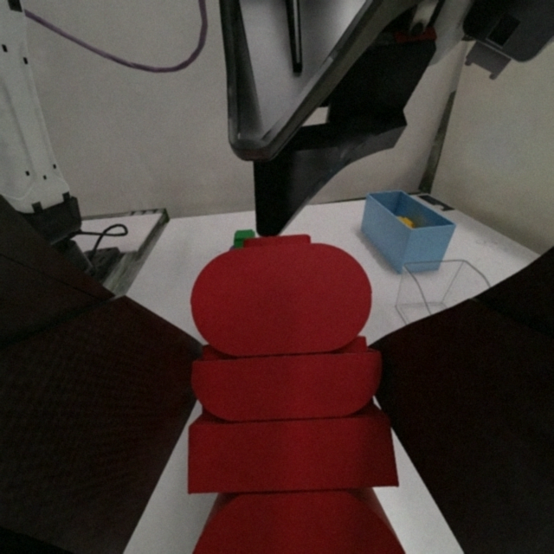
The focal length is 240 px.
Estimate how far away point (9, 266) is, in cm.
2.9
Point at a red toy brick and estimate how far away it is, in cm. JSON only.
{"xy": [293, 286], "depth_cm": 8.5}
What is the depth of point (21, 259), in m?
0.03
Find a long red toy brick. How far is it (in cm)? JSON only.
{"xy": [226, 456], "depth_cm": 7.5}
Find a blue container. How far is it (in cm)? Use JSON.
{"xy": [392, 248], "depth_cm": 40.5}
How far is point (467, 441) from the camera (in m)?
0.05
